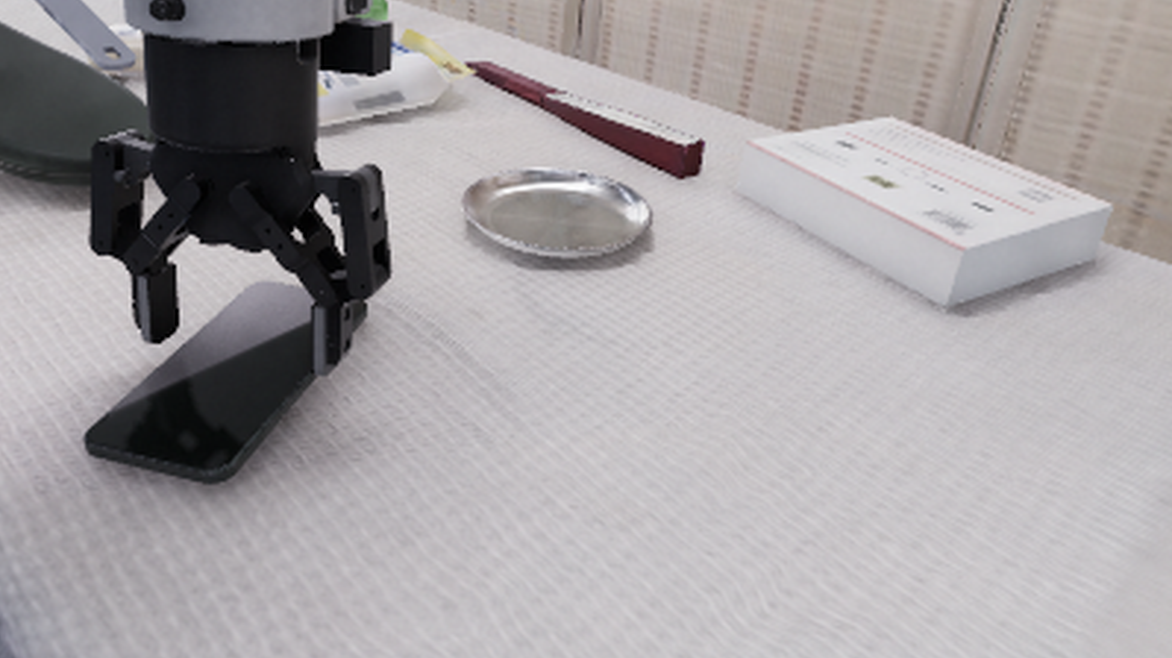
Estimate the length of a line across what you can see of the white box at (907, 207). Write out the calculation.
True size: about 23.9 cm
Opposite edges: (746, 144), (1063, 269)
Apparent size = sqrt((1063 - 746)^2 + (269 - 144)^2) = 341 px
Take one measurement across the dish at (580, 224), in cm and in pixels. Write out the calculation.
True size: about 13.6 cm
Opposite edges: (464, 211), (652, 211)
Apparent size = 652 - 464 = 188 px
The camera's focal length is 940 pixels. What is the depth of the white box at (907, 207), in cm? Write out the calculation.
Depth = focal length * true size / apparent size = 940 * 23.9 / 341 = 65.9 cm
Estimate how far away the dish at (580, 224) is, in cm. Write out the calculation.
Depth = focal length * true size / apparent size = 940 * 13.6 / 188 = 68.0 cm
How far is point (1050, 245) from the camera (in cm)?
64.5
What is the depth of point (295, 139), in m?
0.419
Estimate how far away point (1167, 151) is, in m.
0.880
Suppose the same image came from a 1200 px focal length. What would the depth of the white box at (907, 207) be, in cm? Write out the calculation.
Depth = focal length * true size / apparent size = 1200 * 23.9 / 341 = 84.1 cm
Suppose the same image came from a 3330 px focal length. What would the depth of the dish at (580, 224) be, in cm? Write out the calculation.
Depth = focal length * true size / apparent size = 3330 * 13.6 / 188 = 240.9 cm
